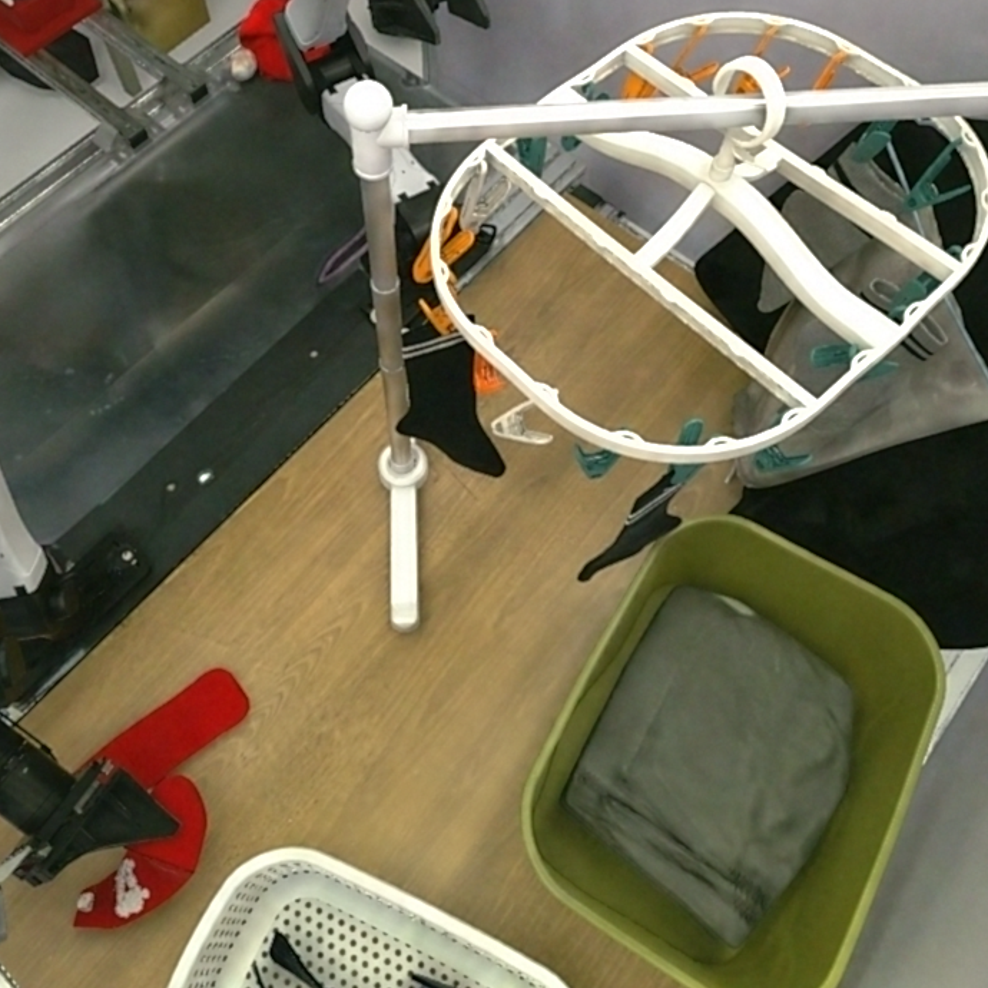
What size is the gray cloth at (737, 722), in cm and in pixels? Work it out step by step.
Physical size ~ 27.1 cm
Edge pixels: (645, 878), (790, 636)
Apparent size = sqrt((790 - 645)**2 + (878 - 636)**2) = 282 px
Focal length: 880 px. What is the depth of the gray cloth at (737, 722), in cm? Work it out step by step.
Distance = focal length * physical size / apparent size = 880 * 27.1 / 282 = 84.6 cm
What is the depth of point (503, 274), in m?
1.180
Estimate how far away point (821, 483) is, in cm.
93.1
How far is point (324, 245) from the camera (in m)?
1.200
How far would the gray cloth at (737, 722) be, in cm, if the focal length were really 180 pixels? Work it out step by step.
Distance = focal length * physical size / apparent size = 180 * 27.1 / 282 = 17.3 cm
